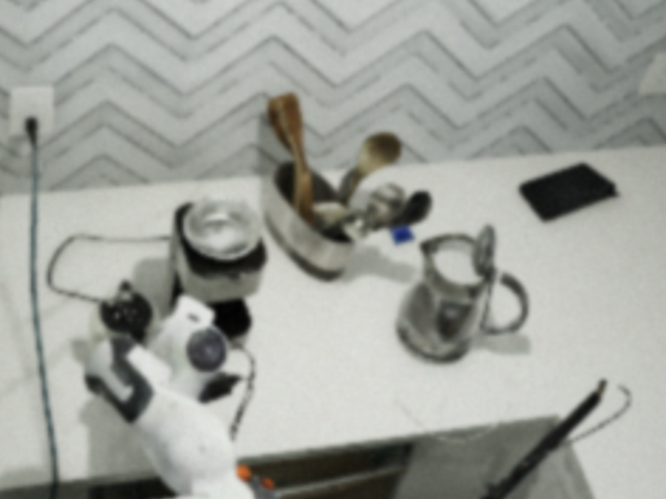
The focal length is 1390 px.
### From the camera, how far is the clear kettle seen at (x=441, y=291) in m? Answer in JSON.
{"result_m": 2.52}

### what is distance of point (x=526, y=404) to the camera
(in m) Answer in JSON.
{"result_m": 2.64}

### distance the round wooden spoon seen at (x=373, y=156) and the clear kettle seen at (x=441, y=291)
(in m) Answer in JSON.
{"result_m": 0.29}

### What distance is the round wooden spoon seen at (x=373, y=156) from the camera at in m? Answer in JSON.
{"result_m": 2.60}

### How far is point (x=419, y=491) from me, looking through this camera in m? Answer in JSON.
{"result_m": 2.80}

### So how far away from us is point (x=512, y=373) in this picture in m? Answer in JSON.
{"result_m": 2.67}

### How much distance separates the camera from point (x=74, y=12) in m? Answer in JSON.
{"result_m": 2.38}

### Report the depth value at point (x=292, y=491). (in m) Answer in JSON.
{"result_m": 2.54}

